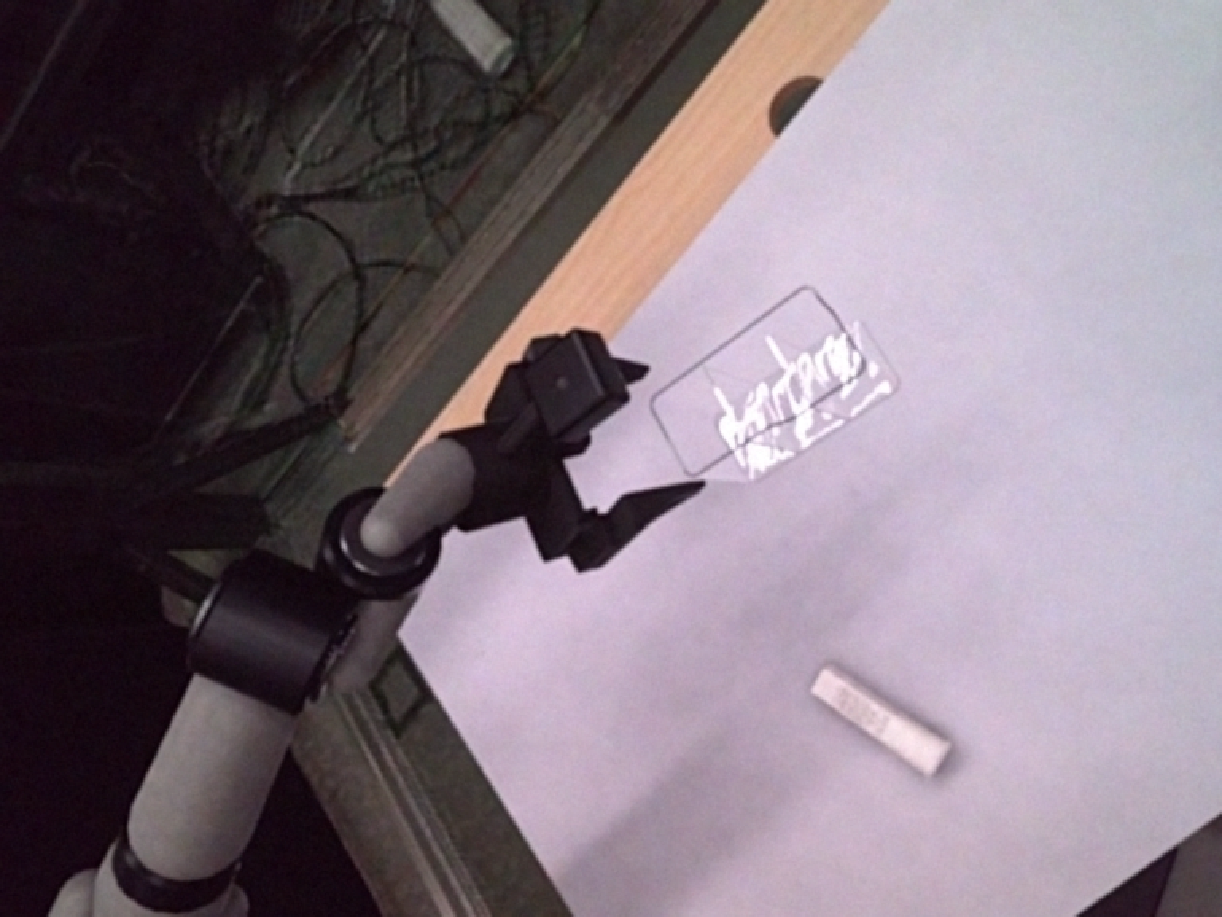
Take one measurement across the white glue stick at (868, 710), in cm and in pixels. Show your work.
Actual size ≈ 6.0 cm
Edges: (819, 676), (898, 732)
Apparent size = √((898 − 819)² + (732 − 676)²) = 97 px
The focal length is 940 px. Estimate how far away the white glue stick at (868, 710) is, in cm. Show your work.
Depth = focal length × actual size / apparent size = 940 × 6.0 / 97 = 58.1 cm
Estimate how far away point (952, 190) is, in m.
0.621
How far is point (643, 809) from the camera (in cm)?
70.4
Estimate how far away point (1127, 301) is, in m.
0.564
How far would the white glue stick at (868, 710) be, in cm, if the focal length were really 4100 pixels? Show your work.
Depth = focal length × actual size / apparent size = 4100 × 6.0 / 97 = 253.6 cm
